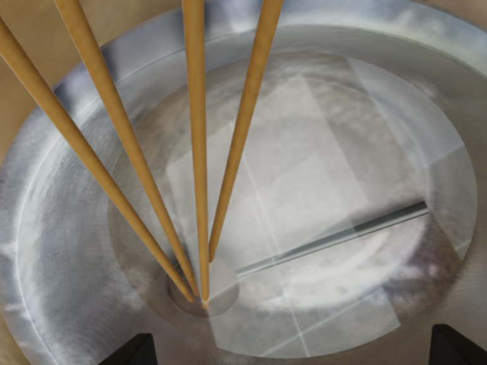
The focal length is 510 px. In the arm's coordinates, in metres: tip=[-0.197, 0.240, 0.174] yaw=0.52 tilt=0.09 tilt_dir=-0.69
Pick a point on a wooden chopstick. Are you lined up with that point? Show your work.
Wooden chopstick: at (271, 16)
Spot straight below the gripper: (275, 106)
Gap right in the image ≈ -0.001 m
Gap up in the image ≈ 0.053 m
Image right, in the arm's axes = (cos(yaw), sin(yaw)) = (cos(0.52), sin(0.52)) = (0.868, 0.497)
Image up, in the arm's axes = (-sin(yaw), cos(yaw)) = (-0.497, 0.868)
Move = gap right · image right + gap up · image up = -0.001 · (0.868, 0.497) + 0.053 · (-0.497, 0.868) = (-0.027, 0.046) m
New position = tip + move = (-0.197, 0.240) + (-0.027, 0.046) = (-0.224, 0.286) m
Distance to move = √((-0.027)² + 0.046²) = 0.053 m
Lined up (within 0.02 m)? 0.053 ≥ 0.02, so no
